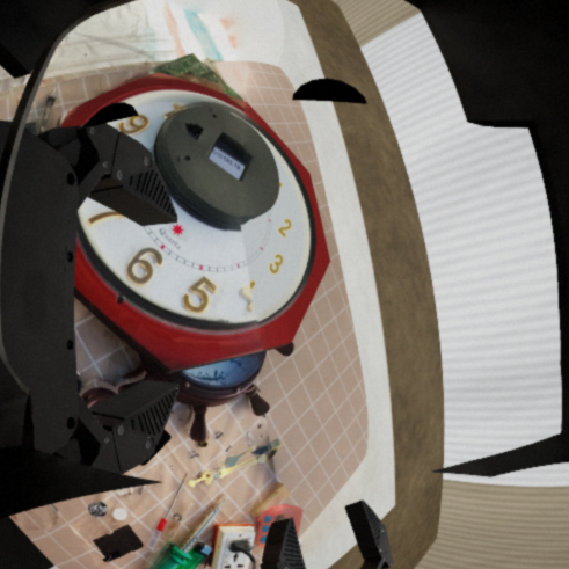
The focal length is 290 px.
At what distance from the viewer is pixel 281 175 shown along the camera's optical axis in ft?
1.531

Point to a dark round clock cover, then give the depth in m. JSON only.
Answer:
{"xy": [209, 185], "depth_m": 0.345}

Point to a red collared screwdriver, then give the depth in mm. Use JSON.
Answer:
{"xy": [159, 530], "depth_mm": 264}

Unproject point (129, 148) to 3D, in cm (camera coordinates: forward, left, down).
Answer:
(11.6, 7.3, -6.4)

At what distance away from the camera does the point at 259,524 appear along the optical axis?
0.341 meters

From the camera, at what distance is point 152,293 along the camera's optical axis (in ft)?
0.931

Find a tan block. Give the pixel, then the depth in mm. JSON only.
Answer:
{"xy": [279, 495], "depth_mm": 375}

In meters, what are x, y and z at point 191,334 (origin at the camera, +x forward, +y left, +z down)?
(0.289, 0.095, 0.051)

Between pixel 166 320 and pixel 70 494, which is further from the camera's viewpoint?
pixel 166 320

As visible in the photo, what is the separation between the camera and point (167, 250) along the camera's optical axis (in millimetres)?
306

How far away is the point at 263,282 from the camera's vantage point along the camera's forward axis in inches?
15.21

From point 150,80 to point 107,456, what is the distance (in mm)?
451

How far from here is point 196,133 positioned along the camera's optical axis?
37.0cm

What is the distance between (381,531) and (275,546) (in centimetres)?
15.0

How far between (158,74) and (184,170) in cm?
19.2

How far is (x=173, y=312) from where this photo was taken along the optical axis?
0.294 metres

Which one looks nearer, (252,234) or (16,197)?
(16,197)

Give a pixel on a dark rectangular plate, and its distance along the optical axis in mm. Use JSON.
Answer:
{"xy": [114, 546], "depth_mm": 224}

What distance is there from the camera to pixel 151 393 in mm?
148

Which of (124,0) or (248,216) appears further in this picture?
(248,216)

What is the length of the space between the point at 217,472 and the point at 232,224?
0.342 metres

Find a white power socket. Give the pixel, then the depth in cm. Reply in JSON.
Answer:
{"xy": [221, 545], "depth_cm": 29.0}
